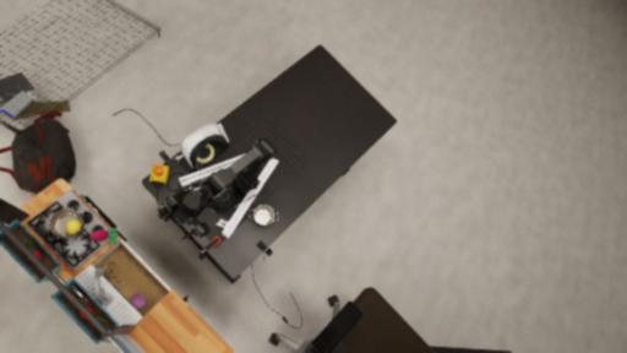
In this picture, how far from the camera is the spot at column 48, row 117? 2.58 meters
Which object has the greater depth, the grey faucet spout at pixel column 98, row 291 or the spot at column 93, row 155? The spot at column 93, row 155
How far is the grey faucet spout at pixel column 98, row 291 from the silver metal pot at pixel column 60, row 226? 0.40 meters
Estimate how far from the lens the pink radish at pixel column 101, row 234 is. 1.93 meters
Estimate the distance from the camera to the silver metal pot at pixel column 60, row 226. 1.93 meters
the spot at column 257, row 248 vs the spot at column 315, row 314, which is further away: The spot at column 315, row 314
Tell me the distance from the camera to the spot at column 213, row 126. 2.05 meters
